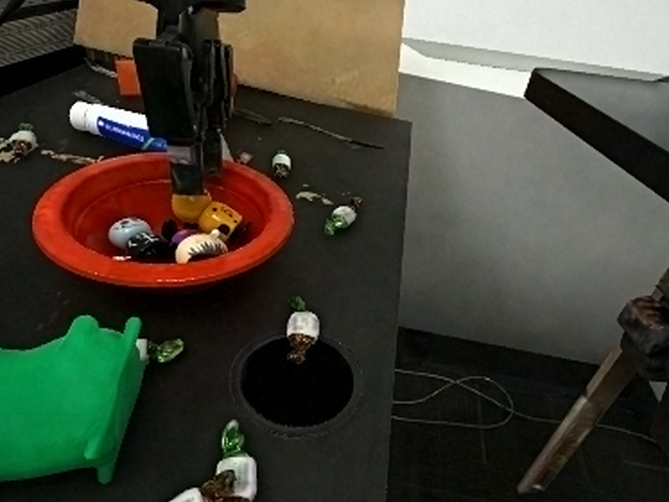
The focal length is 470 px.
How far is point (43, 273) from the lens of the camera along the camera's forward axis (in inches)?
13.96

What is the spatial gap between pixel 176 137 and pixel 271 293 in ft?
0.436

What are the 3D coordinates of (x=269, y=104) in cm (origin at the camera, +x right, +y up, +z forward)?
(-9.4, 21.6, 70.1)

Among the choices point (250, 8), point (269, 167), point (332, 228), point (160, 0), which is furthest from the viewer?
point (250, 8)

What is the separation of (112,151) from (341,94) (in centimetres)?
37.6

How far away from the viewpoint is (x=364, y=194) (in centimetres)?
51.8

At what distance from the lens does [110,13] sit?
68.0 cm

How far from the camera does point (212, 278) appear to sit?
0.982 feet

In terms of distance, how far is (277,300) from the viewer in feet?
1.188

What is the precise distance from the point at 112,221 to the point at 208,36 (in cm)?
16.3

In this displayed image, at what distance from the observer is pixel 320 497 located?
0.804 ft

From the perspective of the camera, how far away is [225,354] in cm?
31.4

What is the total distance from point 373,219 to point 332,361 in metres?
0.185

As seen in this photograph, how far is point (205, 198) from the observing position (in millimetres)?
373

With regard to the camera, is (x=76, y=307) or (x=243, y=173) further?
(x=243, y=173)

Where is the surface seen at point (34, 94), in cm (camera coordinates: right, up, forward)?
(-37.3, 19.6, 61.2)

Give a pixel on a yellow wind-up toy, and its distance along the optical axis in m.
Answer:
(225, 230), 0.373 m

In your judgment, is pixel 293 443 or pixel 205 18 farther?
pixel 205 18
